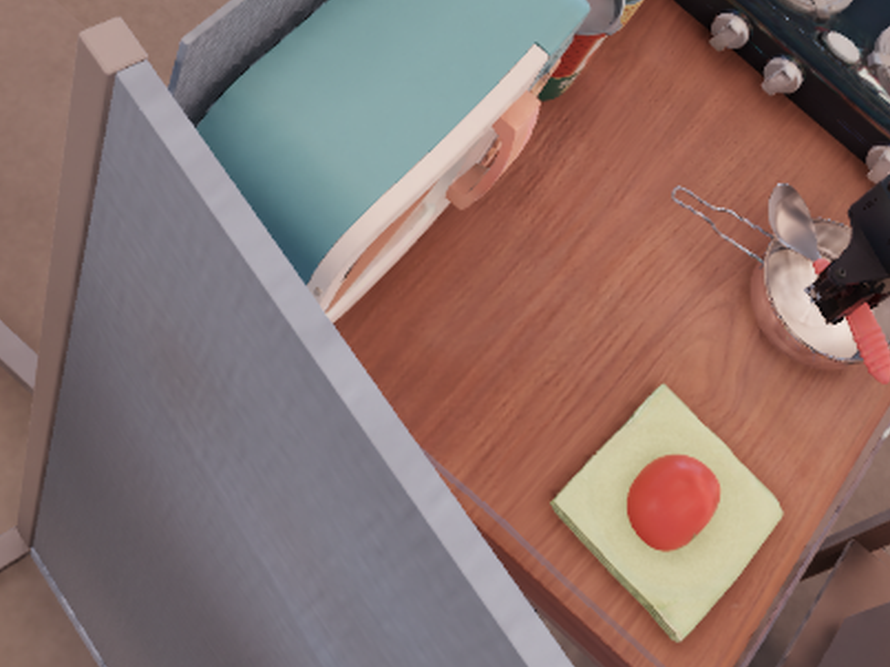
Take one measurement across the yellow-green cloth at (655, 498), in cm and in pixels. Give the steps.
Physical size ~ 10.3 cm
Edges: (602, 446), (735, 578)
Size in the image = sqrt((735 - 602)**2 + (578 - 446)**2) = 187 px
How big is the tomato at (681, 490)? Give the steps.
Physical size ~ 5.5 cm
Edges: (638, 534), (706, 466)
Size in the image = sqrt((706 - 638)**2 + (534 - 466)**2) = 96 px
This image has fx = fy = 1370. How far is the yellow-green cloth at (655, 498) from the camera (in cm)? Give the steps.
Depth = focal length * physical size / size in the image = 1370 * 10.3 / 187 = 75.5 cm
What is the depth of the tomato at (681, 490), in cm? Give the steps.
Depth = focal length * physical size / size in the image = 1370 * 5.5 / 96 = 78.5 cm
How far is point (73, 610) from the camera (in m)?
1.312
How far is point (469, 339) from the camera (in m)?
0.800
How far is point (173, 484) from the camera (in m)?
0.814
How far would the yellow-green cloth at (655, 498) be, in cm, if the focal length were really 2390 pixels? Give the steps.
Depth = focal length * physical size / size in the image = 2390 * 10.3 / 187 = 131.6 cm
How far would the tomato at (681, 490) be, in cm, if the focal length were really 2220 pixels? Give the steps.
Depth = focal length * physical size / size in the image = 2220 * 5.5 / 96 = 127.2 cm
